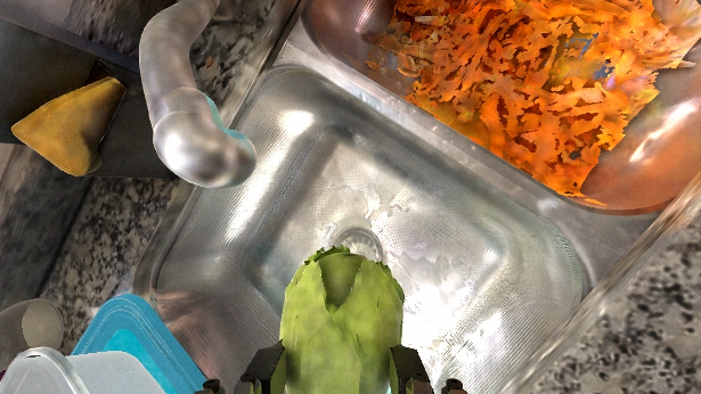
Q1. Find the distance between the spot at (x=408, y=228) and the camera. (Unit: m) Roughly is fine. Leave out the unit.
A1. 0.40

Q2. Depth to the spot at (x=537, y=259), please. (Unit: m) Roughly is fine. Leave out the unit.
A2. 0.31

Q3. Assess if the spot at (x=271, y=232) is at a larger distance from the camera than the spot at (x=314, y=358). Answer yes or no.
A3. yes

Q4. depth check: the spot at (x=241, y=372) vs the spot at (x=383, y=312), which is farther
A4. spot at (x=241, y=372)

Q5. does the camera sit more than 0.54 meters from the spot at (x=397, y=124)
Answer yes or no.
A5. no

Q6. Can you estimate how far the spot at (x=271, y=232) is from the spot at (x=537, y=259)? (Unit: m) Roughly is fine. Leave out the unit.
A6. 0.35

